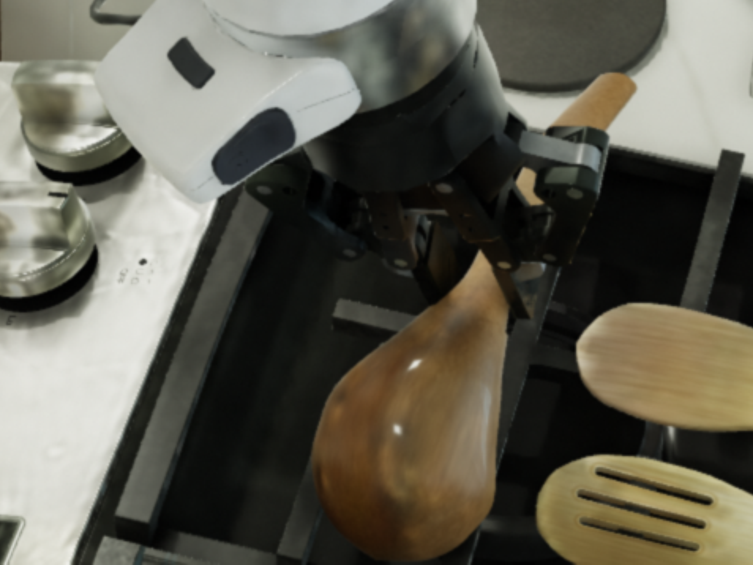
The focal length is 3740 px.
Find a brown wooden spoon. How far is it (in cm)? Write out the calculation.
Position in the image: (423, 409)
Edge pixels: (328, 398), (500, 411)
Apparent span = √((500 - 328)² + (411 - 398)²) = 172 px
Actual span ≈ 6.4 cm
Depth = focal length × actual span / apparent span = 3740 × 6.4 / 172 = 139.2 cm
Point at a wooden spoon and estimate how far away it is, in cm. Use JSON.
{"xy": [698, 381], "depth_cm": 144.9}
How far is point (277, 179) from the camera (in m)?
1.362
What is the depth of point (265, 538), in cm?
145.8
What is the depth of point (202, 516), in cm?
144.9
